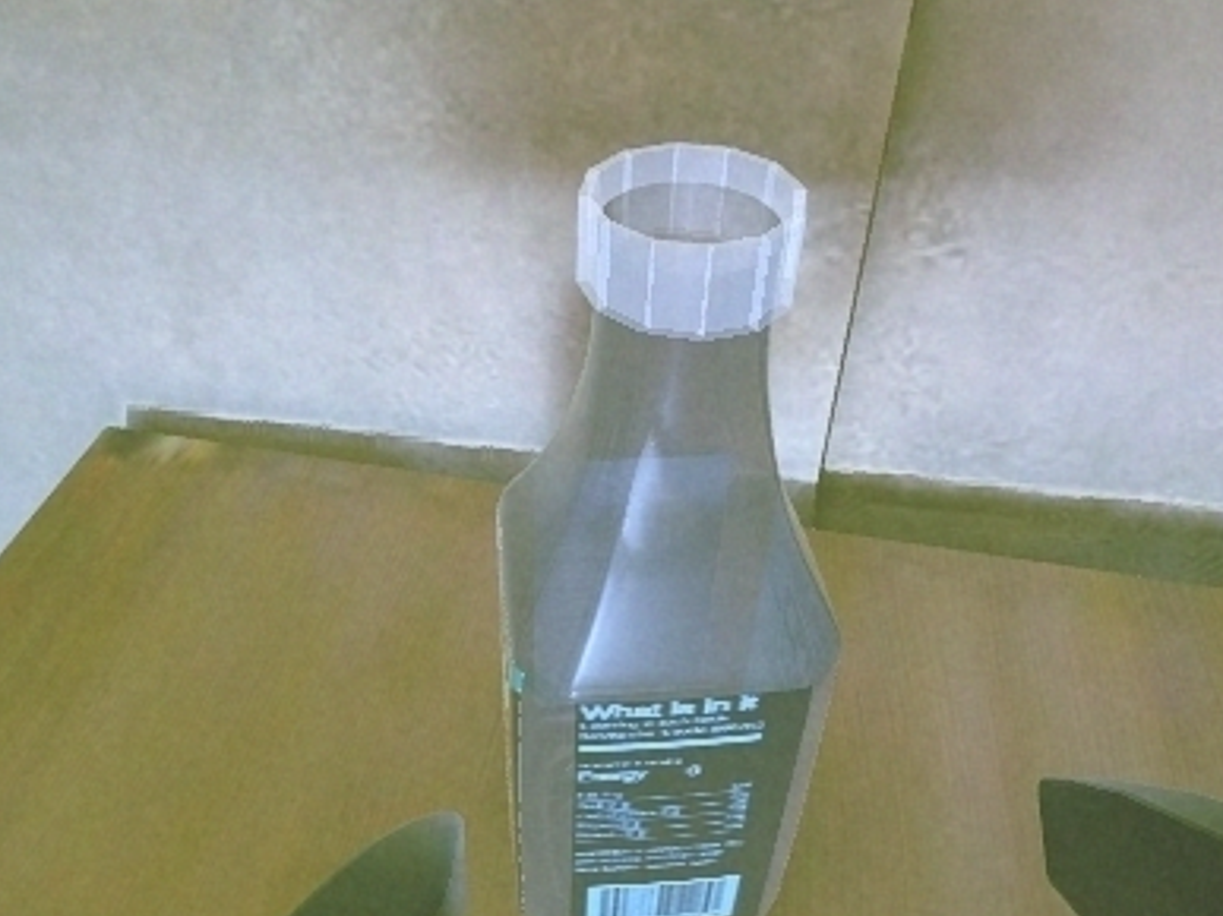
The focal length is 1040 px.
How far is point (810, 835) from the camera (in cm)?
27.6
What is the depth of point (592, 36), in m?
0.310
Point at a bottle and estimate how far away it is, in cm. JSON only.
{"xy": [649, 525], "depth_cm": 18.2}
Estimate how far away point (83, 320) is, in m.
0.410
